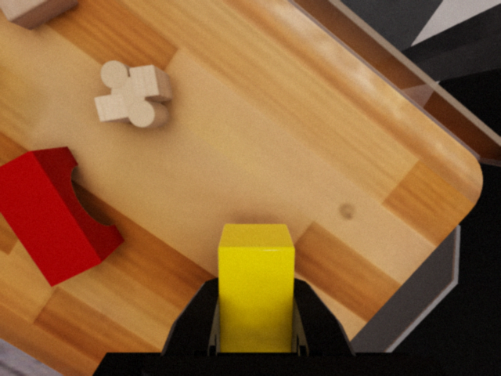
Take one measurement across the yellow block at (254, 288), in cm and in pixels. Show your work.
Physical size ≈ 2.9 cm
Endpoints: (218, 288), (293, 288)
Size in pixels = 293 - 218 = 75 px
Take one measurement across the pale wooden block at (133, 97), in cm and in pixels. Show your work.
Physical size ≈ 2.3 cm
Endpoints: (130, 121), (138, 66)
Size in pixels = sqrt((138 - 130)^2 + (121 - 66)^2) = 56 px
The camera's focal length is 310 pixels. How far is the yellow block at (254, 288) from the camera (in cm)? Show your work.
Distance from the camera = focal length * physical size / size in pixels = 310 * 2.9 / 75 = 12.0 cm
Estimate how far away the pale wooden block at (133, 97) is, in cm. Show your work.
Distance from the camera = focal length * physical size / size in pixels = 310 * 2.3 / 56 = 12.7 cm
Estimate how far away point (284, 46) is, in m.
0.156
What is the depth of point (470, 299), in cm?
43.8
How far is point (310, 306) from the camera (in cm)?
11.3
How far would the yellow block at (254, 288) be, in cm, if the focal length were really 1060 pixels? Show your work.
Distance from the camera = focal length * physical size / size in pixels = 1060 * 2.9 / 75 = 41.0 cm
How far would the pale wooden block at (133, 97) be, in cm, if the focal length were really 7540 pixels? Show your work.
Distance from the camera = focal length * physical size / size in pixels = 7540 * 2.3 / 56 = 309.7 cm
